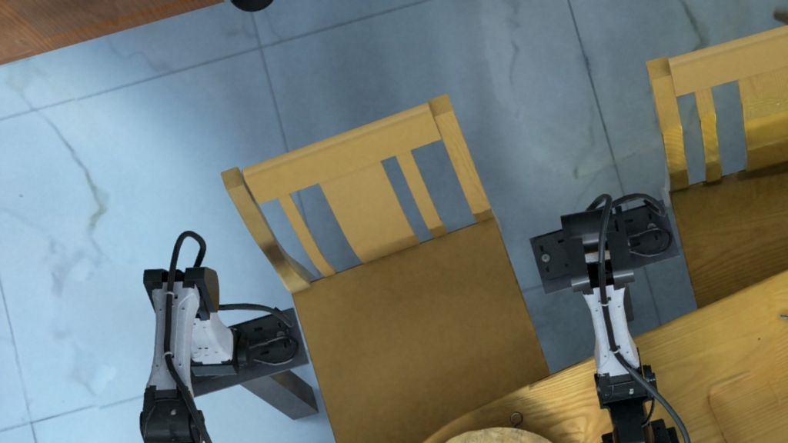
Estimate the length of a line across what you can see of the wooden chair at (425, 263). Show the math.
Physical size ≈ 38.2 cm
Opposite edges: (298, 316), (500, 233)
Apparent size = √((500 − 298)² + (316 − 233)²) = 218 px
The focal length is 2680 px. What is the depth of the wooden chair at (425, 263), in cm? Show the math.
Distance from the camera = focal length × physical size / apparent size = 2680 × 38.2 / 218 = 469.6 cm
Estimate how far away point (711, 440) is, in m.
4.23
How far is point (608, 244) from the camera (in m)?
3.86
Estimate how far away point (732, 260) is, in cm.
460.3
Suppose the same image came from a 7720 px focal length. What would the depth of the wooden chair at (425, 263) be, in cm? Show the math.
Distance from the camera = focal length × physical size / apparent size = 7720 × 38.2 / 218 = 1352.8 cm
